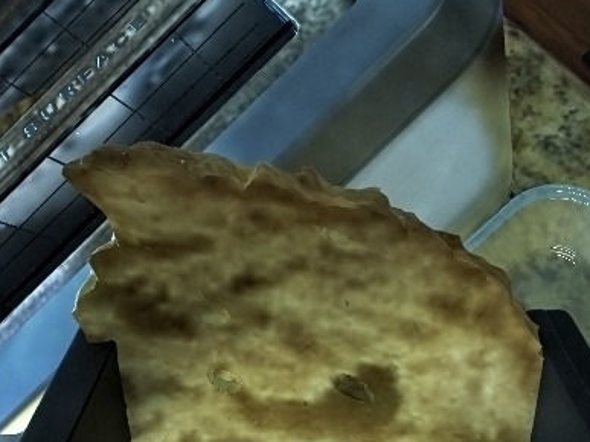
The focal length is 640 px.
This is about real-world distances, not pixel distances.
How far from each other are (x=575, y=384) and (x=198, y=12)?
0.589ft

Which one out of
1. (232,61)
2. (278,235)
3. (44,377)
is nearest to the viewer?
(278,235)

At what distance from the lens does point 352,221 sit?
95 mm

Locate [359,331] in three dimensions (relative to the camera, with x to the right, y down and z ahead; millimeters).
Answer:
(10, 18, 104)

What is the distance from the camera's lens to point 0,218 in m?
0.236

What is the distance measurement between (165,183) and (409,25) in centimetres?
10.3

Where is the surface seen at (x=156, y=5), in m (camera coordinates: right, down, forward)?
(-0.046, -0.072, 0.214)

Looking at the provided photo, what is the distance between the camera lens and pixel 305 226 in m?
0.096

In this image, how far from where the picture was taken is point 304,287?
10.1cm

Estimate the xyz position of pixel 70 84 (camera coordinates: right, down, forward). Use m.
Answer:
(-0.075, -0.046, 0.218)

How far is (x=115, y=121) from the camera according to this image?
0.778 feet

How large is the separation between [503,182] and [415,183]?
3.95 inches

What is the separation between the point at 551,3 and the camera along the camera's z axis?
51.50 inches

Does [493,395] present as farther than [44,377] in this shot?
No

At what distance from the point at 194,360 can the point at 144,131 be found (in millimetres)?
160

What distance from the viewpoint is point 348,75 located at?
17.3 centimetres

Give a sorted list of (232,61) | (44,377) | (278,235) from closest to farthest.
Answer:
(278,235), (44,377), (232,61)

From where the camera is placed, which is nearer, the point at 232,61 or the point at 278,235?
the point at 278,235

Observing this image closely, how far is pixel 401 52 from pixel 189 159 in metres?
0.091

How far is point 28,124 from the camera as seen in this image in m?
0.220

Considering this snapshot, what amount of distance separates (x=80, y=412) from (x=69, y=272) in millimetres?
117

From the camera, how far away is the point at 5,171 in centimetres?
21.9
